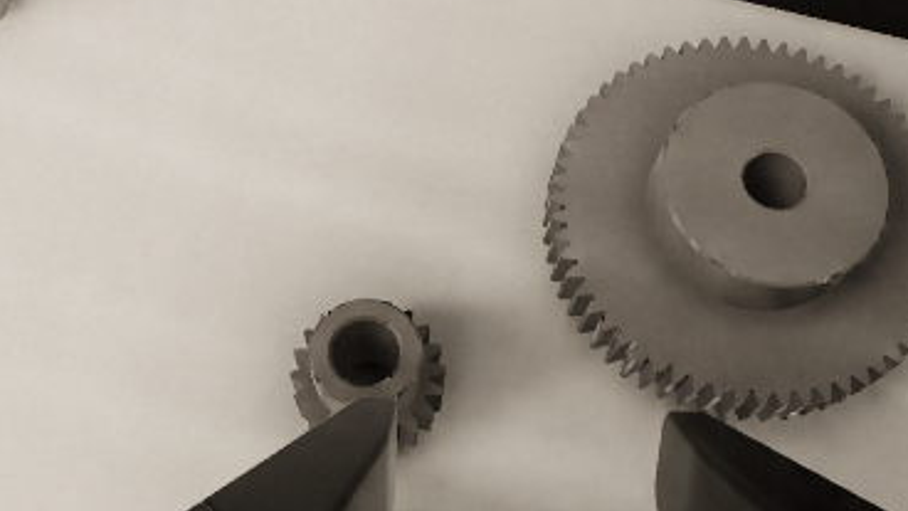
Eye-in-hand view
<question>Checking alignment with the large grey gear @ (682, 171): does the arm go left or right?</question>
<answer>The large grey gear @ (682, 171)? right.</answer>
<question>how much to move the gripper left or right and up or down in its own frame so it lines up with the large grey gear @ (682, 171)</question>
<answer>Shift 2.5 cm to the right and 2.0 cm up.</answer>
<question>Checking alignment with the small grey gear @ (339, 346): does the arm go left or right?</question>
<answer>The small grey gear @ (339, 346)? left.</answer>
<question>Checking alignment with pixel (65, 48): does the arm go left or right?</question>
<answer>Pixel (65, 48)? left.</answer>
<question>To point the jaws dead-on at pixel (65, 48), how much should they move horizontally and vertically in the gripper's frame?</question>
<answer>In the gripper's own frame, pointing the fingers straight at pixel (65, 48) calls for a shift of 7.7 cm to the left and 3.3 cm up.</answer>
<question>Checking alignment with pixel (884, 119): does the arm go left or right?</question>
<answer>Pixel (884, 119)? right.</answer>
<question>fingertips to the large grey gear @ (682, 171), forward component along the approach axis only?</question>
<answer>4.9 cm along the approach axis.</answer>
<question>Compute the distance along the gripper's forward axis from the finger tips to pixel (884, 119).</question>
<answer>About 6.9 cm.</answer>
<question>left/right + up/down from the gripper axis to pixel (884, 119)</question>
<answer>The sideways and vertical offset from the gripper's axis to pixel (884, 119) is 6.0 cm to the right and 2.4 cm up.</answer>
